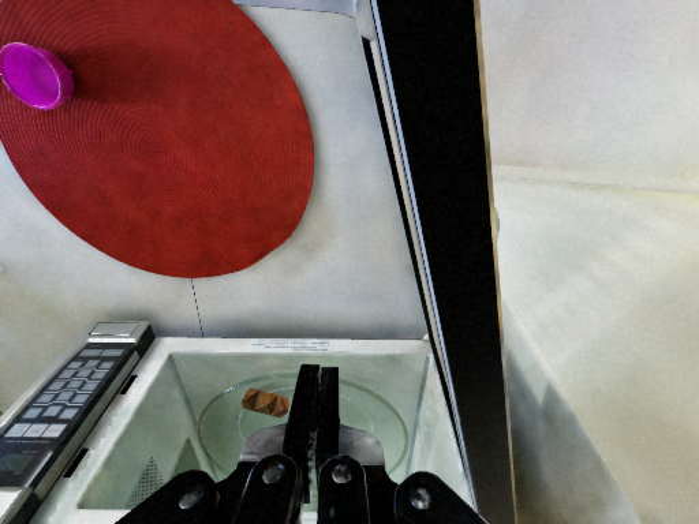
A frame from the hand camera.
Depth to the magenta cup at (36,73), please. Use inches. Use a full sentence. The camera is separated from the magenta cup at (36,73) by 14.5 inches.
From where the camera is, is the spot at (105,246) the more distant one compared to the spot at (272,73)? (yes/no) yes
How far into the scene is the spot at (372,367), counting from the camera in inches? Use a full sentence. The camera's distance to the spot at (372,367) comes out to 21.3 inches.
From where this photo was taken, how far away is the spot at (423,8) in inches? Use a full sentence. Relative to the camera, the spot at (423,8) sits at a depth of 4.0 inches.
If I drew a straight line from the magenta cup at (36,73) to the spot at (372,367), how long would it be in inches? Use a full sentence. distance from the magenta cup at (36,73) to the spot at (372,367) is roughly 21.8 inches
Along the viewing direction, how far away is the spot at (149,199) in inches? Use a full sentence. From the viewpoint of this photo, the spot at (149,199) is 17.7 inches away.
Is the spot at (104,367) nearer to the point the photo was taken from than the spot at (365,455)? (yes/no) no
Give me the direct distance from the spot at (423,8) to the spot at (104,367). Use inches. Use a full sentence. In the real scene, the spot at (423,8) and the spot at (104,367) are separated by 21.3 inches, point to point.
